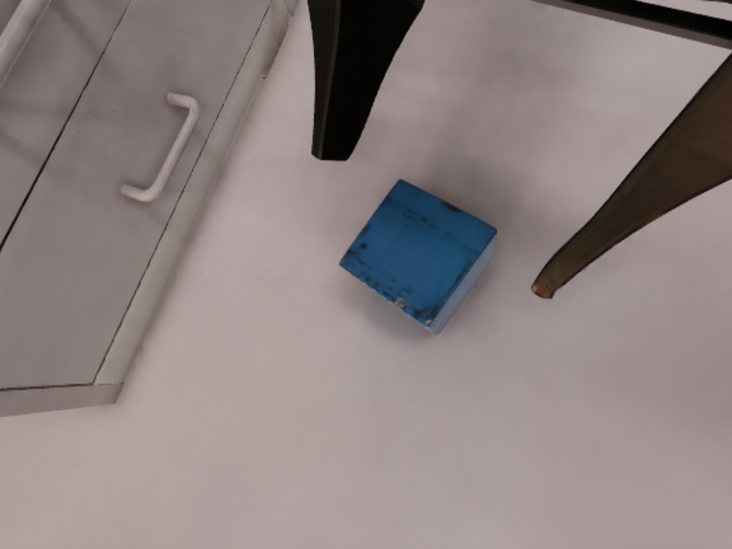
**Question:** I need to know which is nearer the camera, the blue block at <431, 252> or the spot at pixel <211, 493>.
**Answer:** the blue block at <431, 252>

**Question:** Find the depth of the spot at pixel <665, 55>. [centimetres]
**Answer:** 18.7 centimetres

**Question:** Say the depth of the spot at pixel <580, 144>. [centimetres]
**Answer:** 18.8 centimetres

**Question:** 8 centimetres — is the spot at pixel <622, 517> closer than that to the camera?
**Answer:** no

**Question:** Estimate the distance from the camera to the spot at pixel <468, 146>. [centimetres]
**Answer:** 20.6 centimetres

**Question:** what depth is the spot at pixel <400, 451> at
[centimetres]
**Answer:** 17.6 centimetres

